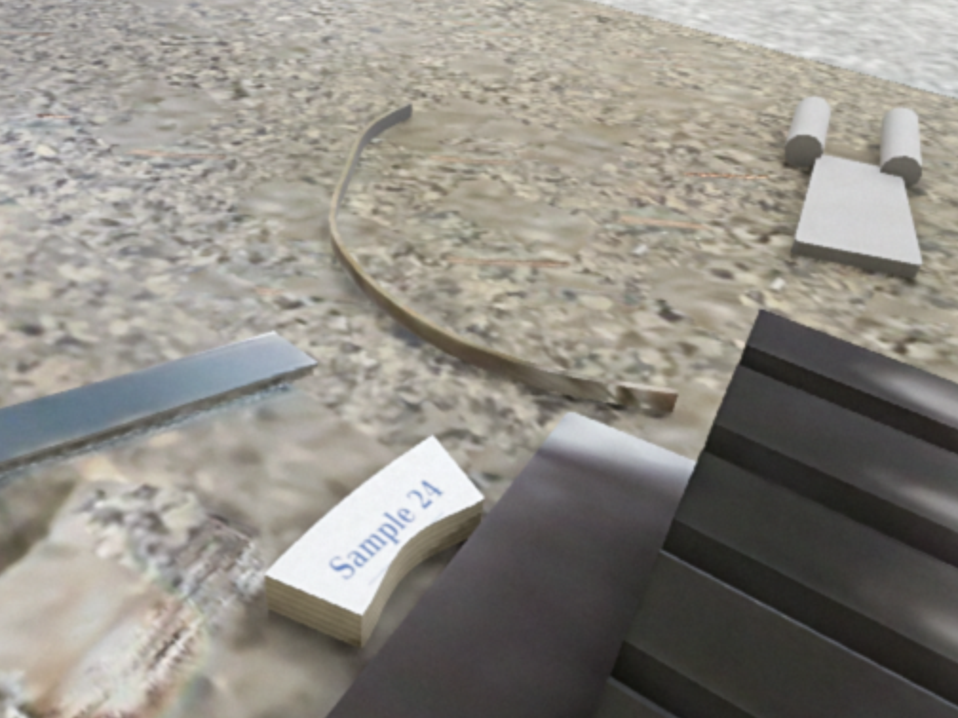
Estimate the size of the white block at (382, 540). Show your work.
True size ≈ 5.0 cm
Endpoints: (301, 622), (457, 466)
Size in the image = sqrt((457 - 301)^2 + (622 - 466)^2) = 221 px
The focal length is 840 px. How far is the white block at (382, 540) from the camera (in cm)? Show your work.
Depth = focal length * true size / size in the image = 840 * 5.0 / 221 = 19.0 cm
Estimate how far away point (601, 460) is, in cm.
20.6
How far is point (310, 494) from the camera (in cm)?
20.8
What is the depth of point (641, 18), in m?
0.546
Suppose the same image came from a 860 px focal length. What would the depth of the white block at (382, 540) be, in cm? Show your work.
Depth = focal length * true size / size in the image = 860 * 5.0 / 221 = 19.5 cm
